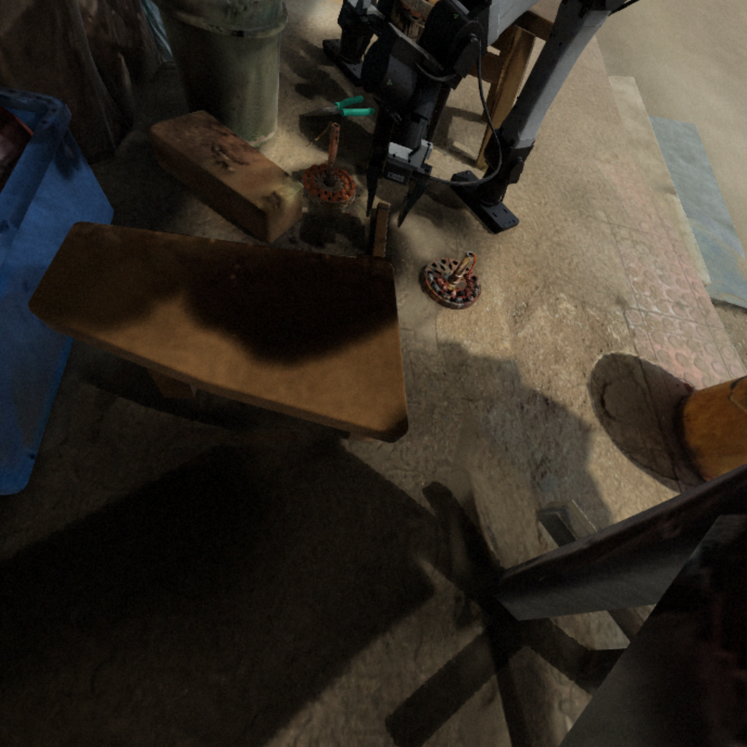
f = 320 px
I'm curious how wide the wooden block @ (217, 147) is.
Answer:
~0.137 m
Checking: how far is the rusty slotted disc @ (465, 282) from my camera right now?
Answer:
~0.684 m
